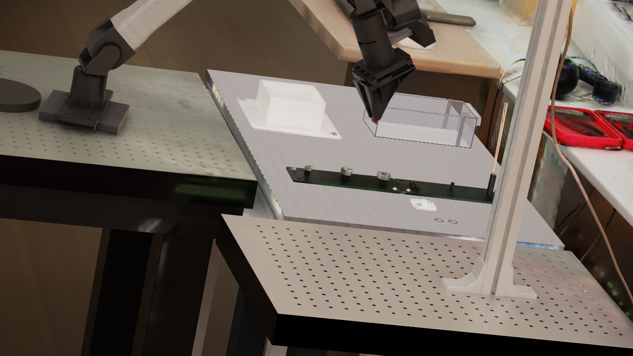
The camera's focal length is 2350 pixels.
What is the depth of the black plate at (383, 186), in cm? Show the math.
True size ~ 20.0 cm
Edge pixels: (288, 174), (398, 186)
Apparent size = sqrt((398 - 288)**2 + (186 - 174)**2) = 111 px
Depth = focal length * true size / apparent size = 2350 * 20.0 / 111 = 423.4 cm
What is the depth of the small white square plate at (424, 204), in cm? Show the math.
True size ~ 4.3 cm
Edge pixels: (410, 203), (435, 205)
Apparent size = sqrt((435 - 410)**2 + (205 - 203)**2) = 25 px
Depth = focal length * true size / apparent size = 2350 * 4.3 / 25 = 404.2 cm
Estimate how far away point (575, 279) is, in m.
3.90
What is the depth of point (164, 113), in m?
4.27
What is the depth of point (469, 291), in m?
3.74
